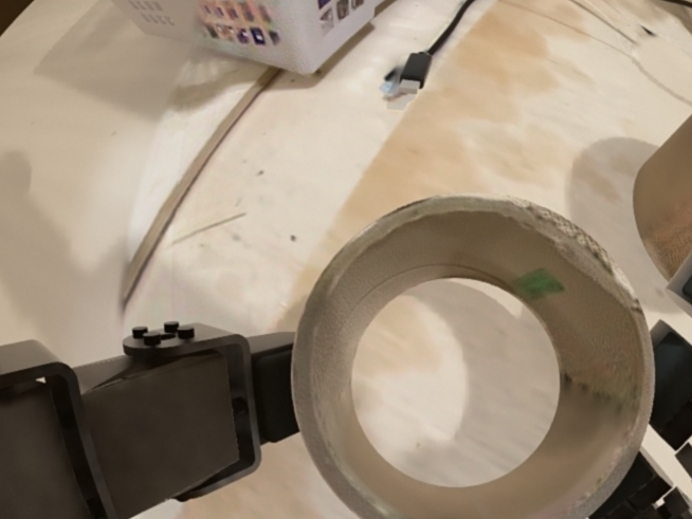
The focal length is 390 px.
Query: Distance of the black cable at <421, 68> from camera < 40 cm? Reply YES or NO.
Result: YES
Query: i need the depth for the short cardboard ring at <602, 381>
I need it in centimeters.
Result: 8.6 cm
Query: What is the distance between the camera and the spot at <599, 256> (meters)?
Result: 0.079 m
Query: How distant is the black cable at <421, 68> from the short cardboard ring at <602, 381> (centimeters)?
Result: 17.0 cm
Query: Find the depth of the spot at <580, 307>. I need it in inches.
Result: 3.8 in
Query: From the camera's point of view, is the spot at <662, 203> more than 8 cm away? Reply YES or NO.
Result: YES
